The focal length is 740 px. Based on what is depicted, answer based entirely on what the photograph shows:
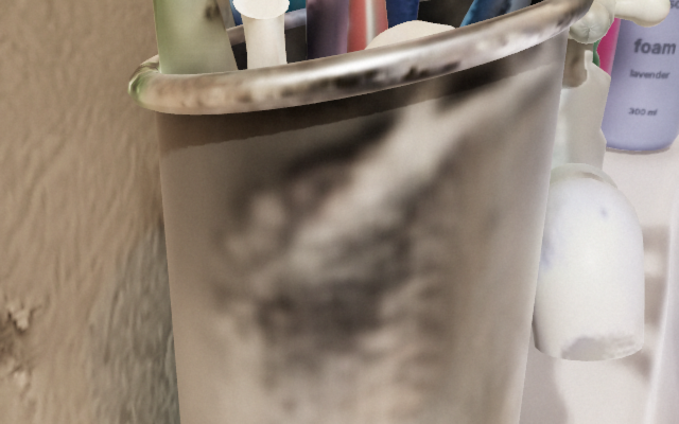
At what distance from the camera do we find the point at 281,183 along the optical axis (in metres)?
0.093

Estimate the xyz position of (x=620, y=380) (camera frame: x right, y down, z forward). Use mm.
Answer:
(87, 52, 229)

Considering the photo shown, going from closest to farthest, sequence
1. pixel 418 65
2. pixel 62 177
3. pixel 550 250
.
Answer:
pixel 418 65, pixel 62 177, pixel 550 250

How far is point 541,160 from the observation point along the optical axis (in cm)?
11.3

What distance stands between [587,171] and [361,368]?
116 millimetres

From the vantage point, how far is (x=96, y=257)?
0.148 metres

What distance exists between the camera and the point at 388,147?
92 mm

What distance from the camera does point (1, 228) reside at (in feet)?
0.412

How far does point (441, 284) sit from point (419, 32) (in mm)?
35

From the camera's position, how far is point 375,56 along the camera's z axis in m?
0.084

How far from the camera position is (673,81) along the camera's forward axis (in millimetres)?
381

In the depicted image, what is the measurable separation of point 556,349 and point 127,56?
0.106 meters

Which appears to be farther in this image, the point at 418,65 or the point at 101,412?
the point at 101,412

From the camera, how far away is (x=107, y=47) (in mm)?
139

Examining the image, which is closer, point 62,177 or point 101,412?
point 62,177

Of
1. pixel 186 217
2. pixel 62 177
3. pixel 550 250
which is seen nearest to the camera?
pixel 186 217

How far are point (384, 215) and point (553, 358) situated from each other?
0.164 meters

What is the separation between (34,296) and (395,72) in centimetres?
8.7

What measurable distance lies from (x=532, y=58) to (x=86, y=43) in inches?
3.16

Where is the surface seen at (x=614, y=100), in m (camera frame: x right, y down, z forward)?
(0.145, -0.059, 0.389)

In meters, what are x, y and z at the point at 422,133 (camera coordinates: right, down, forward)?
(0.010, -0.010, 0.092)

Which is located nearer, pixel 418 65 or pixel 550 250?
pixel 418 65

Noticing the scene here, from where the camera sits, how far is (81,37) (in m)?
0.132
